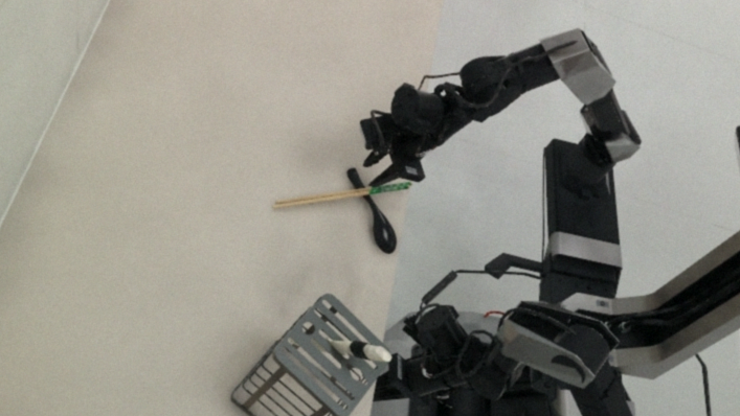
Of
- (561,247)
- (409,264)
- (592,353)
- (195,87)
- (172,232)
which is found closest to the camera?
(592,353)

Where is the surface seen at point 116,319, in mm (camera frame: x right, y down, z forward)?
(-363, 160, 1246)

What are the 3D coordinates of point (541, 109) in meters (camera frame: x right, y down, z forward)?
(0.562, -0.324, 2.824)

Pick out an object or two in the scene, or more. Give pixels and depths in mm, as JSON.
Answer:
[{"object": "wooden chopstick", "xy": [399, 185], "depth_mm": 1473}, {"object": "dark gray rack", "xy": [356, 386], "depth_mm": 1085}, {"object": "white knife", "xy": [363, 349], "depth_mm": 1039}, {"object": "black spoon", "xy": [387, 240], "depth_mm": 1423}]

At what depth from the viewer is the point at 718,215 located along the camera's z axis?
282.1 centimetres

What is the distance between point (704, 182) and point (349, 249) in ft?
6.138

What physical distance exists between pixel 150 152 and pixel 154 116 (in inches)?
2.78

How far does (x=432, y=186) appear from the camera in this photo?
2.537 meters

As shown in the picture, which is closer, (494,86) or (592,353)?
(592,353)

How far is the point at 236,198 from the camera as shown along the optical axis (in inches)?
55.17

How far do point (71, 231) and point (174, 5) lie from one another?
0.490 meters

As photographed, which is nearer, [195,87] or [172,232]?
[172,232]

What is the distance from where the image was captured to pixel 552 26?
3.039m

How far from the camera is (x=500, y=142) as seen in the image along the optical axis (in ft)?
8.857

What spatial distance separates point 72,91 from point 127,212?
0.238 m

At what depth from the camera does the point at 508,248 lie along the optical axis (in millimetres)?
2506

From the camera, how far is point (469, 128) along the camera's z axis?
2.691m

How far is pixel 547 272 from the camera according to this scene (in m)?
1.603
